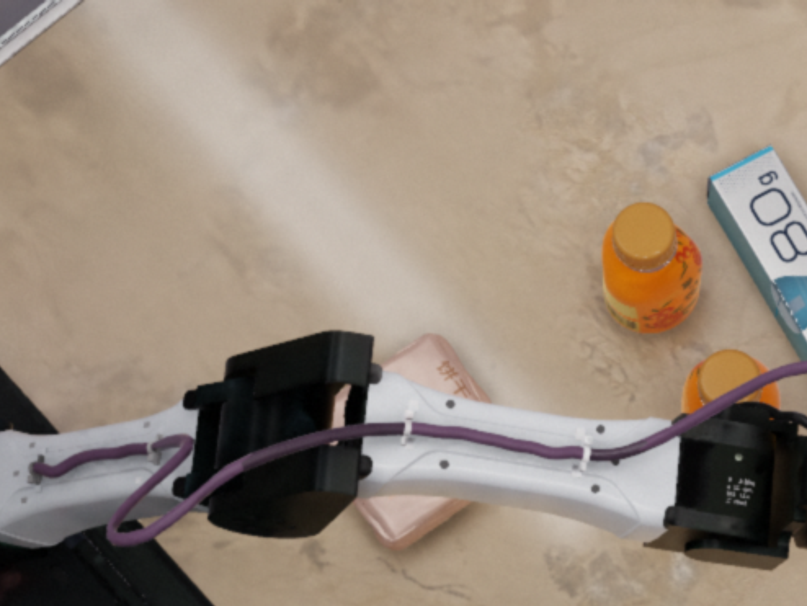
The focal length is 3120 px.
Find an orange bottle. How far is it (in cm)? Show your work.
Pixel: (650, 299)
Endpoints: (602, 275), (700, 280)
Apparent size = sqrt((700 - 602)^2 + (280 - 275)^2) = 98 px
Real size ≈ 6.7 cm
Depth = focal length * real size / apparent size = 3120 * 6.7 / 98 = 213.3 cm
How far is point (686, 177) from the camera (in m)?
2.108
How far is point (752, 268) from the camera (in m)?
2.076
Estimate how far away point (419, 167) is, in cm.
210.3
